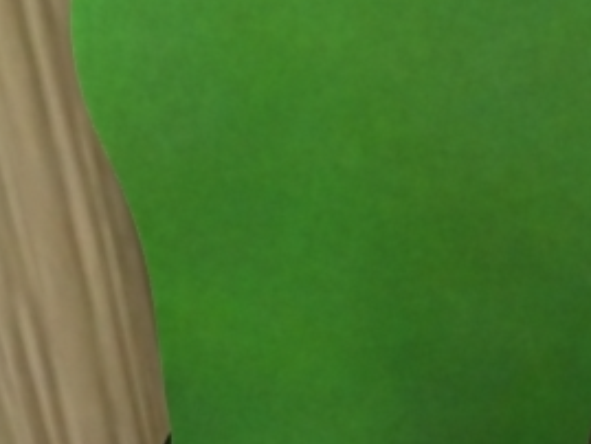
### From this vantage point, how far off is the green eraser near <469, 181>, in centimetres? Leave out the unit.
8.4

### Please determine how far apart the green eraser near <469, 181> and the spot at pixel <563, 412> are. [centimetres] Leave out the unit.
1.9

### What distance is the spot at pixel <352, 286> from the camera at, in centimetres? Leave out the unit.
8.8

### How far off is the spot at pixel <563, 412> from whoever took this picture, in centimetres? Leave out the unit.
9.1

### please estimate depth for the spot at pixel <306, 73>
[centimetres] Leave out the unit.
8.2

